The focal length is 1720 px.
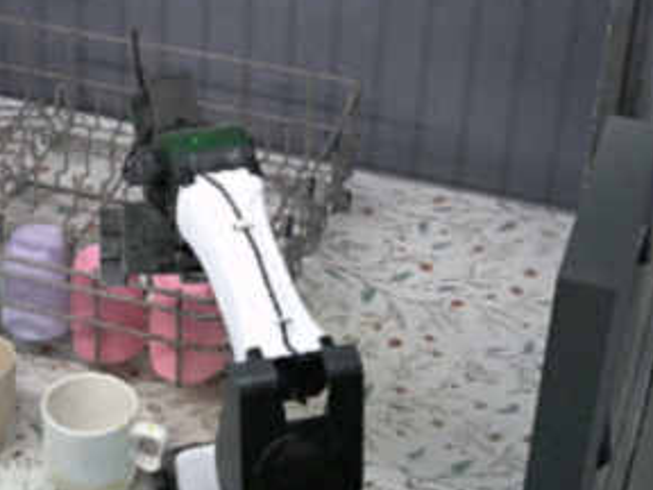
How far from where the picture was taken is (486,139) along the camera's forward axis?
2.128 m

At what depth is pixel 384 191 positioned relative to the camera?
6.952ft

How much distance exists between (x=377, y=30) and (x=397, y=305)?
14.40 inches

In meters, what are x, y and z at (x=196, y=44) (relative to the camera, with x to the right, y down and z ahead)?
(-0.165, -0.255, 2.180)

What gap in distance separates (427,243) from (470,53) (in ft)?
0.778

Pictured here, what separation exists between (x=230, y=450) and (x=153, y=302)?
0.489 meters

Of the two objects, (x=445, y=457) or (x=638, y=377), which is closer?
(x=445, y=457)

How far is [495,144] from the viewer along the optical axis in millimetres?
2128

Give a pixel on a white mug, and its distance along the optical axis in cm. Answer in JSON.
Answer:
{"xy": [89, 414], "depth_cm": 166.8}

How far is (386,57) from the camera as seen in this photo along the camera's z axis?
210.8cm

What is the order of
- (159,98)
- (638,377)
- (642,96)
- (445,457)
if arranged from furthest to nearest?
(638,377) → (445,457) → (159,98) → (642,96)

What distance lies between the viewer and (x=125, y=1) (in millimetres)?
2176

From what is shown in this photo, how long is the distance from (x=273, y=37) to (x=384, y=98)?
15.8cm

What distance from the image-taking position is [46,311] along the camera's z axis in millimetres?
1715

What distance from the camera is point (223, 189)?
4.182 feet

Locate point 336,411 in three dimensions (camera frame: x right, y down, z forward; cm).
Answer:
(0.7, 11.4, 118.9)

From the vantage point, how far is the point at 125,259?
1464 millimetres

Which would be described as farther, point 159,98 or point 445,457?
point 445,457
